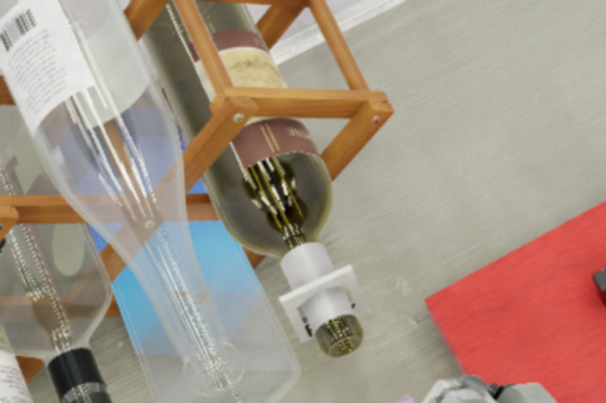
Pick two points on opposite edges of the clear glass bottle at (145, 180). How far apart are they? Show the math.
Real size ≈ 6.8 cm
Endpoints: (78, 212), (182, 163)
Size in pixels = √((182 - 78)² + (212 - 163)²) = 115 px
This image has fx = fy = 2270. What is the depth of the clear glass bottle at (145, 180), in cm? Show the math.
Distance = focal length · real size / size in pixels = 2270 · 6.8 / 115 = 134.2 cm
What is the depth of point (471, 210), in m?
1.583
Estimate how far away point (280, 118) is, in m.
1.428
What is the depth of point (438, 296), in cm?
150.4
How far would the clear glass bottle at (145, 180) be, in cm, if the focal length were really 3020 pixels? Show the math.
Distance = focal length · real size / size in pixels = 3020 · 6.8 / 115 = 178.6 cm
